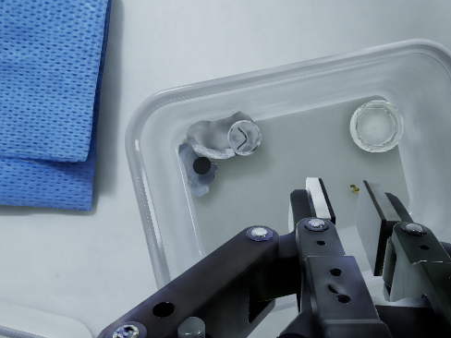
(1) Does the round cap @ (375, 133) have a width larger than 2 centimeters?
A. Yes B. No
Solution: A
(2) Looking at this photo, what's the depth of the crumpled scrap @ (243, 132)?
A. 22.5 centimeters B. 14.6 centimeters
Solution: A
